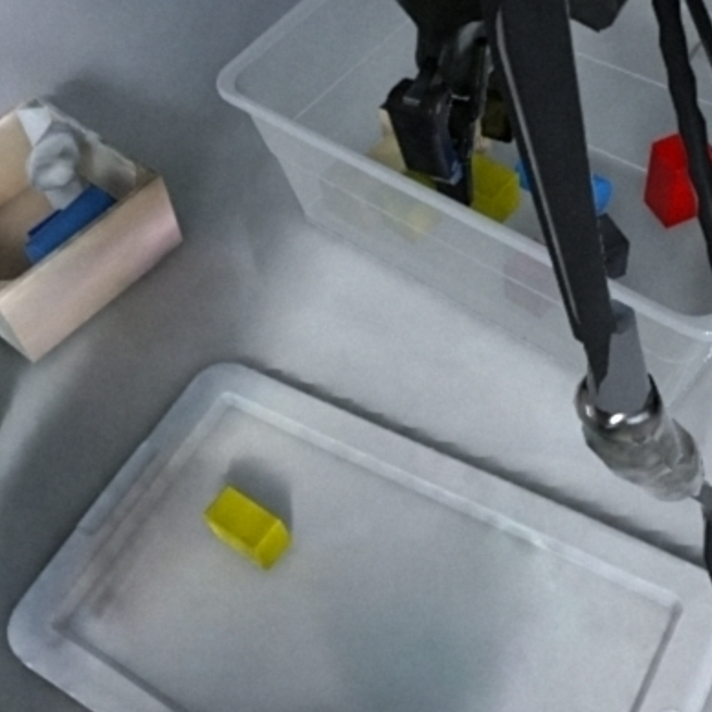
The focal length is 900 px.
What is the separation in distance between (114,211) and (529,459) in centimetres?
29.6

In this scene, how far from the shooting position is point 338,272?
1.964 feet

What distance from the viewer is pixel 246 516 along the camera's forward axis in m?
0.46

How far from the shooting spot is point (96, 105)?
742mm

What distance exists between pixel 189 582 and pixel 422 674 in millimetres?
135

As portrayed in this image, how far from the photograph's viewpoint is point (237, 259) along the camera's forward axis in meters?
0.62

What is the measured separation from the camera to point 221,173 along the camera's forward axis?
673mm

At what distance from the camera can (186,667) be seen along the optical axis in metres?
0.45

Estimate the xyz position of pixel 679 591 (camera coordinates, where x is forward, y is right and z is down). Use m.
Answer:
(0.423, 0.156, 0.114)

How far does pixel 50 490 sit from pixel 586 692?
1.061 feet

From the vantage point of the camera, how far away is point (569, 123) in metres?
0.09

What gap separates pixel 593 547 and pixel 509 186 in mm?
242

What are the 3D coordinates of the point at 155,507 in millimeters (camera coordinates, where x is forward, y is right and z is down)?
(509, -113, 86)

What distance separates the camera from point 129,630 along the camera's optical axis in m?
0.47
